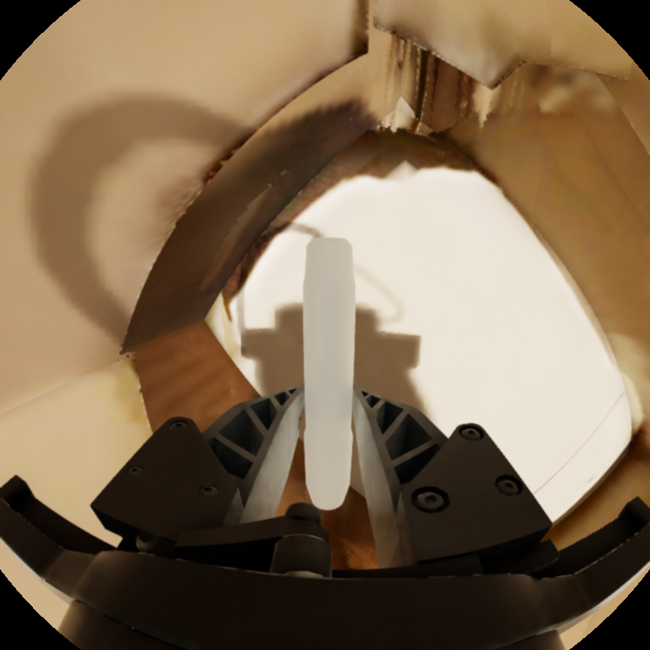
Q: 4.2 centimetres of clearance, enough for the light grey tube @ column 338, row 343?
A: Yep
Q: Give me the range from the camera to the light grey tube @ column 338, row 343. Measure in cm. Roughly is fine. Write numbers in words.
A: Nine centimetres
